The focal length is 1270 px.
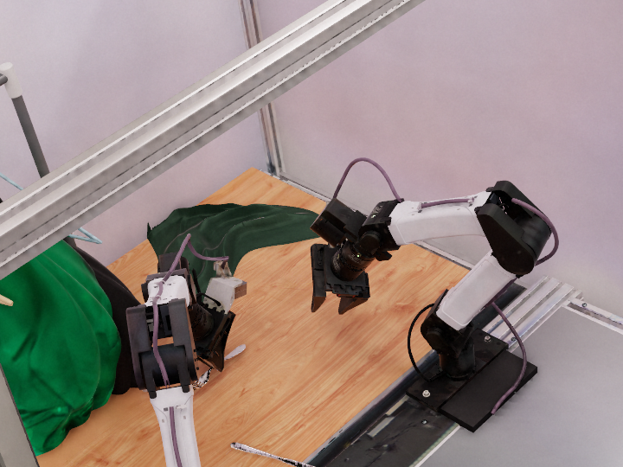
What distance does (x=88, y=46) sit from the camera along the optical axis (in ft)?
7.889

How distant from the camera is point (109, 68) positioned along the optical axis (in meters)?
2.462

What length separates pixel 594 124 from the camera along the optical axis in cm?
216.7

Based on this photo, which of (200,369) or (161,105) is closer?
(161,105)

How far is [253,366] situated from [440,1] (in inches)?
29.60

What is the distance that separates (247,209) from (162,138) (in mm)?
1584

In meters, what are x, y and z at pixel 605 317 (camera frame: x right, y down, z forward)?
(0.545, 0.156, 2.351)

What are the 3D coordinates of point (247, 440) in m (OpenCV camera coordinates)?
(-0.112, 0.364, 2.220)

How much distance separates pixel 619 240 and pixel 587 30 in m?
0.414

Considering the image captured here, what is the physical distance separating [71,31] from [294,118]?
610mm

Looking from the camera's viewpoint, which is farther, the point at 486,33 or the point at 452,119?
the point at 452,119

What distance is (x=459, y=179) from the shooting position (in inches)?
98.49

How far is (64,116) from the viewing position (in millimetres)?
2424

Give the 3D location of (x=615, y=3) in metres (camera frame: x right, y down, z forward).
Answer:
(0.478, -0.361, 1.997)

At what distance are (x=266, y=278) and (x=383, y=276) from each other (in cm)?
23.7

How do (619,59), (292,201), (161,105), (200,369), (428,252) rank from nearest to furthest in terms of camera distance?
(161,105) < (619,59) < (200,369) < (428,252) < (292,201)

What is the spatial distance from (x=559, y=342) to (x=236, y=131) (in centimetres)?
89.1

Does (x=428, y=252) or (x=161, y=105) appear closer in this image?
(x=161, y=105)

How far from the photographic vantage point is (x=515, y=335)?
228.3 cm

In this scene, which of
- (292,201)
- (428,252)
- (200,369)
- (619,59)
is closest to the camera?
(619,59)

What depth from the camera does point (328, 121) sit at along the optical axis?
106.69 inches

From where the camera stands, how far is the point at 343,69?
257.8 centimetres

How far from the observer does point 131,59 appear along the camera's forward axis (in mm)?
2494
